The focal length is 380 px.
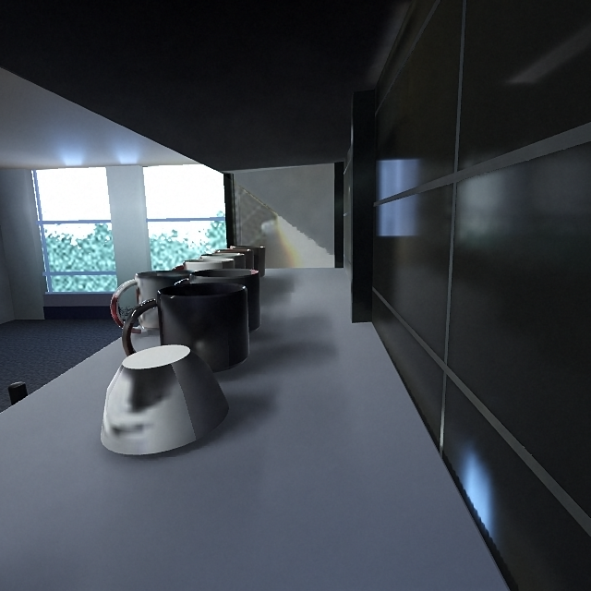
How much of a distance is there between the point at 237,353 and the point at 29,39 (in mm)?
278

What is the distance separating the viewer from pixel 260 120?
0.527 metres

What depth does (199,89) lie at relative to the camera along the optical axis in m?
0.390

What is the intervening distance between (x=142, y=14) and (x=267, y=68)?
13.1 centimetres

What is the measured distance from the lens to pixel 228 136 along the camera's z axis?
60.1 cm

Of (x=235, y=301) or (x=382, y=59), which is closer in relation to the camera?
(x=235, y=301)

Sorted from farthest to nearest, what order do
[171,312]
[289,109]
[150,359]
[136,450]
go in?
[289,109]
[171,312]
[150,359]
[136,450]

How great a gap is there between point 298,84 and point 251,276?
209 mm

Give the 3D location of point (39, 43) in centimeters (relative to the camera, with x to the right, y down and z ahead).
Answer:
(-18.3, -18.0, 27.5)

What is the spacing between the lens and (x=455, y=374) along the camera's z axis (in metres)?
0.201

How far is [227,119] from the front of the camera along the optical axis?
508mm

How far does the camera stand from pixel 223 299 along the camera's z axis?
32.8 cm

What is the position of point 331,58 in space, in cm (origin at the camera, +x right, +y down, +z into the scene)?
(3.3, -21.3, 34.6)

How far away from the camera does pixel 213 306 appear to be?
1.064 ft

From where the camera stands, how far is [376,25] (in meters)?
0.293

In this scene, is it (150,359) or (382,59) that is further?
(382,59)

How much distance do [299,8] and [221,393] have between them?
0.270 m
